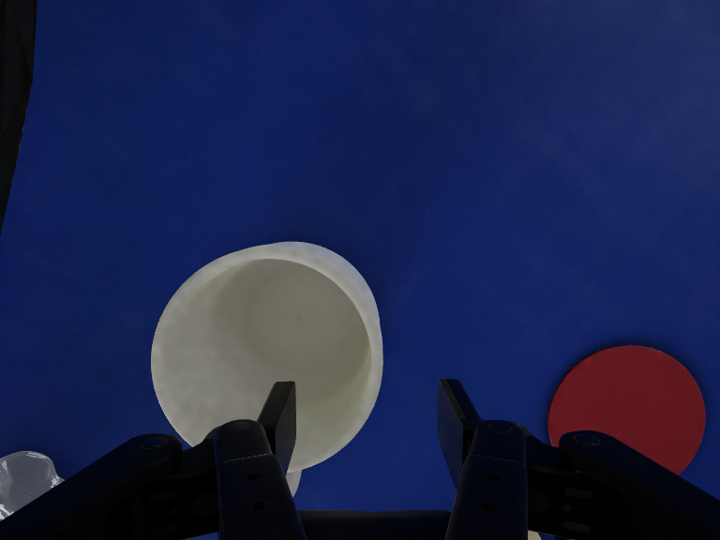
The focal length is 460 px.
- Find the distance between the spot at (x=300, y=381) and the camera.
[1] 25.4 centimetres
[2] 11.9 centimetres
[3] 54.3 centimetres
- [1]
- camera to the spot at (x=579, y=433) distance pls
[1] 2.9 centimetres
[2] 1.5 centimetres
[3] 10.8 centimetres
[4] 5.6 centimetres
- [3]
- Tell me if the spot at (x=682, y=154) is farther away than the spot at (x=273, y=467).
[1] Yes
[2] No
- [1]
- Let me know the depth of the spot at (x=397, y=381).
[1] 6.4 centimetres
[2] 3.2 centimetres
[3] 26.6 centimetres
[4] 13.1 centimetres
- [3]
- From this vantage point, how far off is the spot at (x=275, y=409)?
[1] 13.0 centimetres
[2] 19.7 centimetres
[3] 29.9 centimetres
[4] 8.6 centimetres
- [1]
- From the camera, how far is the spot at (x=32, y=210)?
[1] 7.2 centimetres
[2] 16.9 centimetres
[3] 26.0 centimetres
[4] 11.0 centimetres
- [3]
